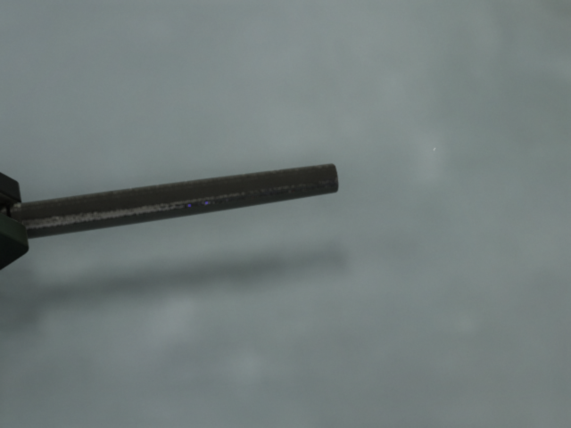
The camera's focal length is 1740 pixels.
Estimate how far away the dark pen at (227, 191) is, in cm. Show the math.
True size: about 8.2 cm
Edge pixels: (23, 221), (338, 176)
Apparent size = sqrt((338 - 23)^2 + (221 - 176)^2) = 318 px
Distance = focal length * true size / apparent size = 1740 * 8.2 / 318 = 44.9 cm
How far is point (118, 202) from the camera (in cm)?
44.8
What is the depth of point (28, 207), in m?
0.45
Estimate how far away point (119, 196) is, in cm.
44.8
